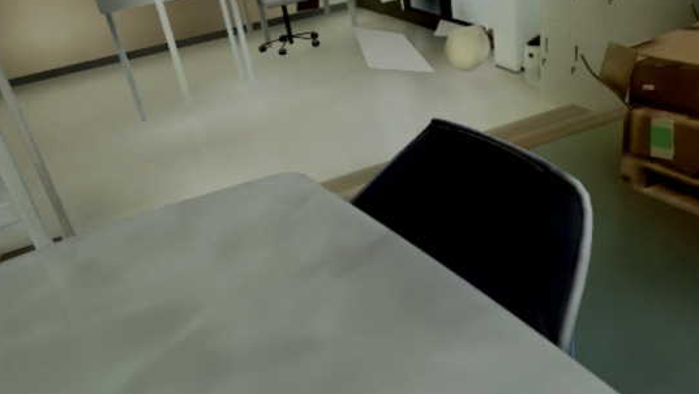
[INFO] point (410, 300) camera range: 61cm.
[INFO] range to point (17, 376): 60cm.
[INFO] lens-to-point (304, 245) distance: 73cm.
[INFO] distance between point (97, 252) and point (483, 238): 50cm.
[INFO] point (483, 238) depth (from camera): 73cm.
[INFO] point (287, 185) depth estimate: 89cm.
